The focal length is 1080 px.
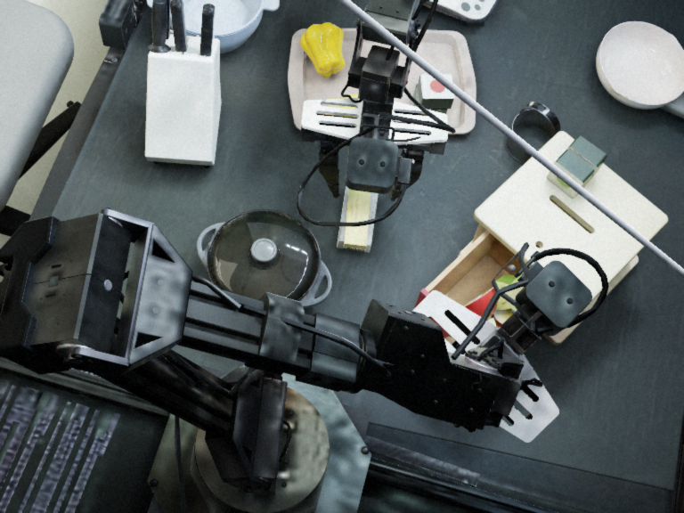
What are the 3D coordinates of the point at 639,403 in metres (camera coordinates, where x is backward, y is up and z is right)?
(-1.167, -0.158, 0.320)

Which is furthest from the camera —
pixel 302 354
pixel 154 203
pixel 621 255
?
pixel 154 203

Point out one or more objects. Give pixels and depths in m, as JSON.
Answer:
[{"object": "white block", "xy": [178, 97], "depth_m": 1.168}, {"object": "knife handle", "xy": [208, 19], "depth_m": 1.126}, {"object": "toy kitchen knife", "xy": [180, 40], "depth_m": 1.145}, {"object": "frying pan", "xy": [645, 72], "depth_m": 1.347}]

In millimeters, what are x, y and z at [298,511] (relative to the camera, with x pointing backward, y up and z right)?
(-1007, -237, -40)

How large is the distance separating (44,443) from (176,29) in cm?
44.9

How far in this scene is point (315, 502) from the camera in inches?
40.14

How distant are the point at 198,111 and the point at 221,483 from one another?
0.42 metres

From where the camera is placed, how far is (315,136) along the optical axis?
111.6cm

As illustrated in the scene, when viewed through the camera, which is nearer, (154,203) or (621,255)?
(621,255)

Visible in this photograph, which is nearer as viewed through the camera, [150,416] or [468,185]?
[150,416]

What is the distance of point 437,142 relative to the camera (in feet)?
3.62

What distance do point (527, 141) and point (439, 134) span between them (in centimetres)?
22.7

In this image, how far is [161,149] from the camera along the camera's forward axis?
1.20 m

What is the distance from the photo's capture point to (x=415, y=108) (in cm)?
113.2

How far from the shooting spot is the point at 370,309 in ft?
2.58

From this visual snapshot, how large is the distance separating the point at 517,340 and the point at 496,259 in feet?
1.01

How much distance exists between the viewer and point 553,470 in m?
1.13

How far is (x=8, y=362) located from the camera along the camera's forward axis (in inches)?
43.97
